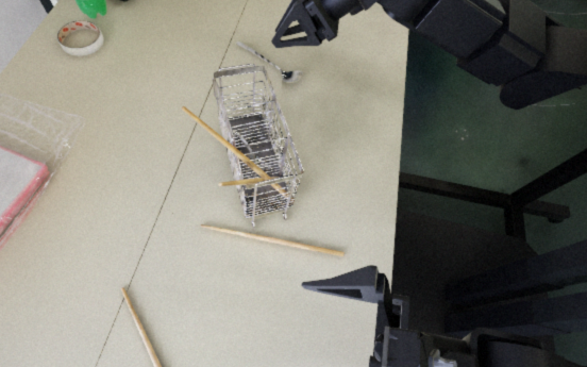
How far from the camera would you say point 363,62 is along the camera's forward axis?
2.517 ft

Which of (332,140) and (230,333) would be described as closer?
(230,333)

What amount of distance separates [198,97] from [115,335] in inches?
17.47

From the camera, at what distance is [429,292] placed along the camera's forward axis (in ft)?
3.536

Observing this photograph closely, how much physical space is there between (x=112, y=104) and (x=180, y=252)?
1.084ft

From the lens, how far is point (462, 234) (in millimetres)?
1184

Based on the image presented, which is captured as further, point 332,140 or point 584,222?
point 584,222

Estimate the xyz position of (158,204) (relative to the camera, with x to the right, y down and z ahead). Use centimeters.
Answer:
(-22.7, 3.6, 55.7)

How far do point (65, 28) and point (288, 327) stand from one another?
741 millimetres

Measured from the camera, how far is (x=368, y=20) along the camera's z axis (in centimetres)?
83.3

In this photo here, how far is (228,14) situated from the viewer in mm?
787

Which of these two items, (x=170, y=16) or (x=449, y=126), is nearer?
(x=170, y=16)

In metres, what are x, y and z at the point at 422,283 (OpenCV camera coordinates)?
(0.411, 0.321, 1.088)

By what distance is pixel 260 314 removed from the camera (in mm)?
500

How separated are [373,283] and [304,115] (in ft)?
1.464

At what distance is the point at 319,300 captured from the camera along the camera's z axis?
520mm

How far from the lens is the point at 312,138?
0.656 meters
